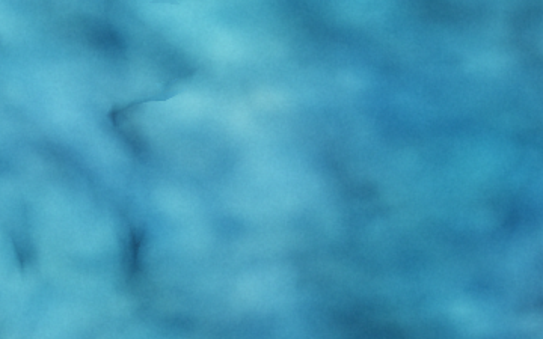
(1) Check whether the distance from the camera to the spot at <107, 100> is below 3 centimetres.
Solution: nope
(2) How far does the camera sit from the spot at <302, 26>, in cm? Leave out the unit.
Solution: 7
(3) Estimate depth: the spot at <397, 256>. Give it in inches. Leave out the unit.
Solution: 3
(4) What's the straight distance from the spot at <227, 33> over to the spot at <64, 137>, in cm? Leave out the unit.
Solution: 1
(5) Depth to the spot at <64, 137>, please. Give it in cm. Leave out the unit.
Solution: 7
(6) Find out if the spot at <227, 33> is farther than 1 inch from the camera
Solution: yep
